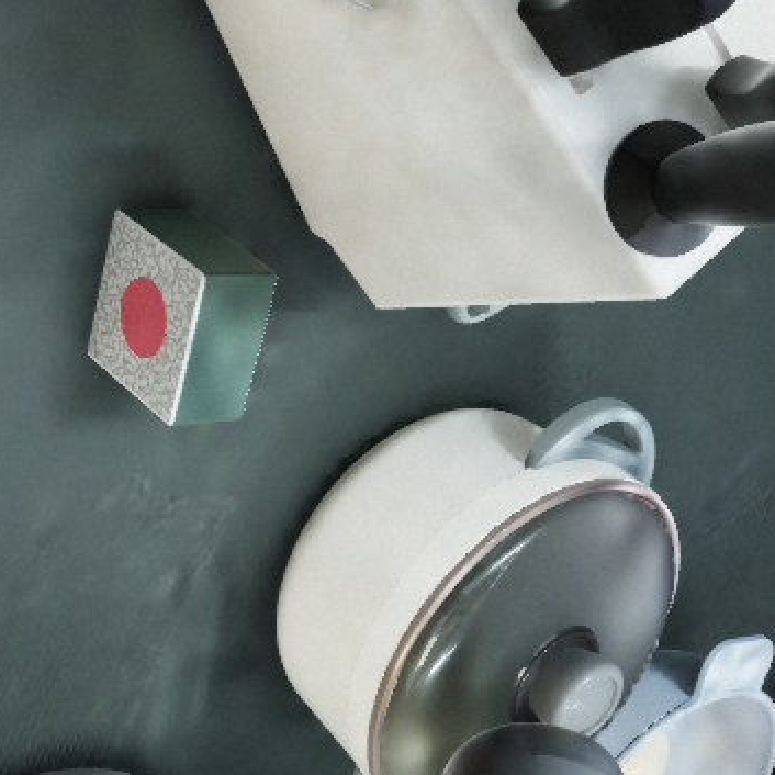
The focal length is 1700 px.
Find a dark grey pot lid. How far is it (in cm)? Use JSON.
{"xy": [547, 629], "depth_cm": 47.1}
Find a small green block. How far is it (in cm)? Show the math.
Pixel: (183, 279)
Edge pixels: (160, 419), (200, 219)
Size in pixels = sqrt((200 - 160)^2 + (419 - 219)^2) = 204 px
True size ≈ 4.8 cm
Distance from the camera = focal length * true size / size in pixels = 1700 * 4.8 / 204 = 40.0 cm
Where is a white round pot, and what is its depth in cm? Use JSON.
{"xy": [345, 653], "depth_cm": 46.3}
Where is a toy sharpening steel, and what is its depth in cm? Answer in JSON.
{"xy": [736, 181], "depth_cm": 26.7}
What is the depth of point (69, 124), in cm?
36.9
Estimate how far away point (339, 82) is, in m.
0.347
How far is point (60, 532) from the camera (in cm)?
43.0
